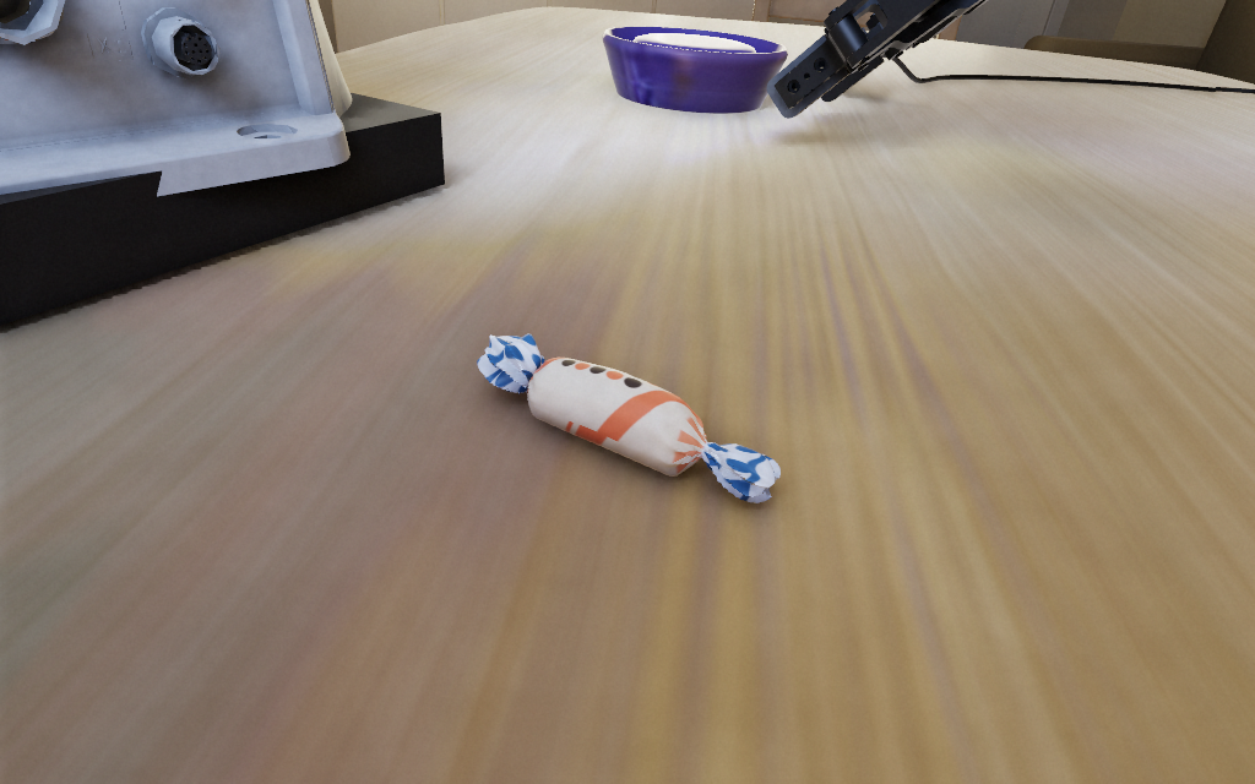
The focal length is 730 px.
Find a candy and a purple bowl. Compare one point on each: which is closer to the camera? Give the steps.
Candy: pixel (623, 403), depth ≈ 14.1 cm
Purple bowl: pixel (732, 81), depth ≈ 44.0 cm
Depths: 14.1 < 44.0
Answer: candy
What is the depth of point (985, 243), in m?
0.285
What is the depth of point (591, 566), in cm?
12.5
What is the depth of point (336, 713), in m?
0.098
